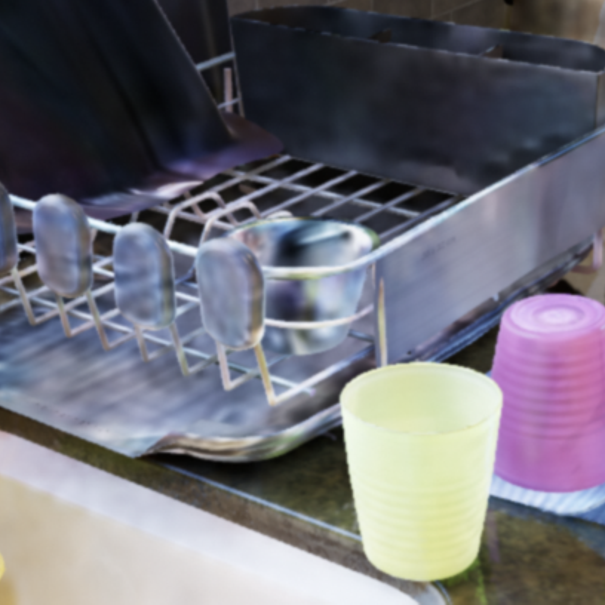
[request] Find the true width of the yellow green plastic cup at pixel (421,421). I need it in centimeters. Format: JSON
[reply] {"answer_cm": 6.6}
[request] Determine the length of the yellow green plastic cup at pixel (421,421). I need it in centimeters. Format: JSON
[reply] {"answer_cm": 10.7}
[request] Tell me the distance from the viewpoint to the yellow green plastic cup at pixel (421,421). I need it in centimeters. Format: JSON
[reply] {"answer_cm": 83.6}
